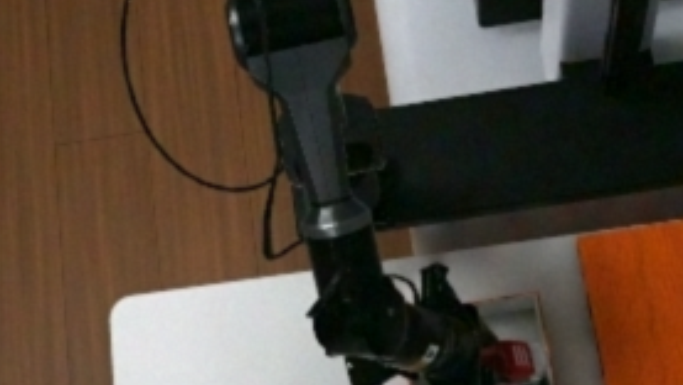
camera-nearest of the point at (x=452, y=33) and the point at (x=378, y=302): the point at (x=378, y=302)
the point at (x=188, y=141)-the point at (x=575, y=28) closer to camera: the point at (x=575, y=28)
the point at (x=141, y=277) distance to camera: 2.42 meters
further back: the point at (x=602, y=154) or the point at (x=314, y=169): the point at (x=602, y=154)
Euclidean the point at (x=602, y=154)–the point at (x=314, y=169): 0.49 meters
